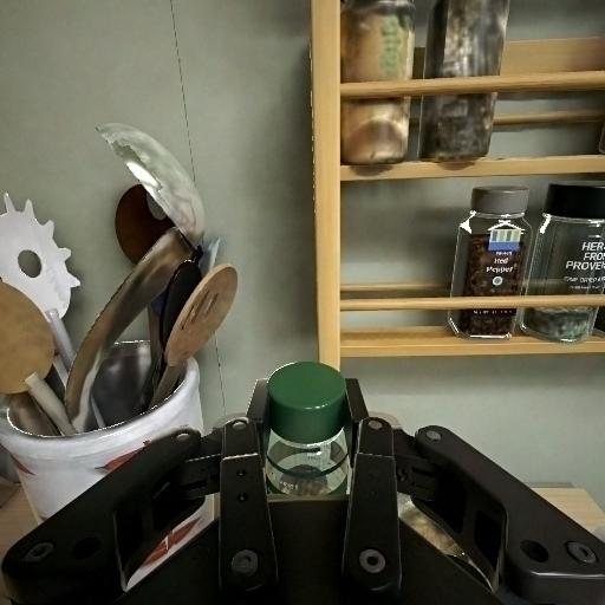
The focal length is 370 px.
Q1. What is the lateral distance, with direction, from the gripper tips to the wooden spice shelf at 528,60? Measure in millimetres.
A1. Seen from the wrist camera, the wooden spice shelf at 528,60 is offset from the fingertips by 160 mm to the right.

Q2. What is the lateral distance, with direction, from the gripper tips to the ladle? Measure in millimetres.
A2. Seen from the wrist camera, the ladle is offset from the fingertips by 76 mm to the left.

Q3. What is the lateral distance, with direction, from the gripper tips to the metal utensil at 83,376? Measure in millimetres.
A3. Seen from the wrist camera, the metal utensil at 83,376 is offset from the fingertips by 151 mm to the left.

Q4. What is the lateral distance, with direction, from the gripper tips to the slotted wooden spoon at 193,331? Measure in millimetres.
A4. Seen from the wrist camera, the slotted wooden spoon at 193,331 is offset from the fingertips by 78 mm to the left.

Q5. What is the lateral distance, with direction, from the gripper tips to the crushed red pepper bottle at 496,274? Measure in millimetres.
A5. Seen from the wrist camera, the crushed red pepper bottle at 496,274 is offset from the fingertips by 134 mm to the right.

Q6. How far should the end effector advance along its axis to be level with the ladle? Measure in millimetres.
A6. The along-axis distance from the fingertips to the ladle works out to 73 mm.

Q7. Going 200 mm along the direction the fingers point: short of the wooden spice shelf at 528,60 still?
A7. No

